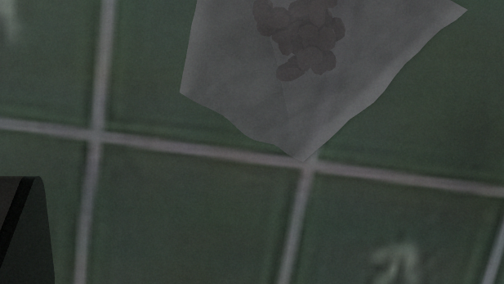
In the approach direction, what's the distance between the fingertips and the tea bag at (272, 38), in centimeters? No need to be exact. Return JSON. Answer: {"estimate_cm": 6}
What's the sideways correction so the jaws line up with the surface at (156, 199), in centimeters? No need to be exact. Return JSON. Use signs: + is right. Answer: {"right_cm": -3}
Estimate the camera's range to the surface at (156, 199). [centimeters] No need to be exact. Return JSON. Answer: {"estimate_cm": 21}
